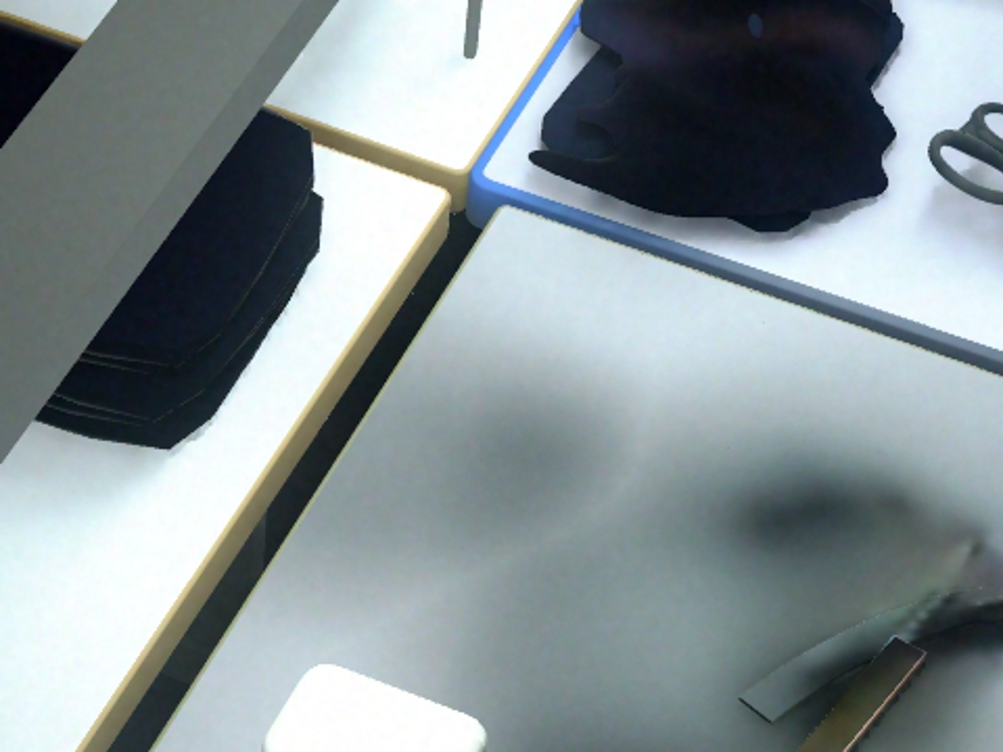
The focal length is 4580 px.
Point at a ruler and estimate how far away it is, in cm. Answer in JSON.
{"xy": [893, 675], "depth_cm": 276.1}
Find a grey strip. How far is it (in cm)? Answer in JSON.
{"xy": [788, 690], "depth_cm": 274.9}
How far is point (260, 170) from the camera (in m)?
2.88
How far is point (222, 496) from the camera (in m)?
2.82
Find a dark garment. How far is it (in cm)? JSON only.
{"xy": [692, 80], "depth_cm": 309.4}
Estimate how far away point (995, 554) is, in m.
2.85
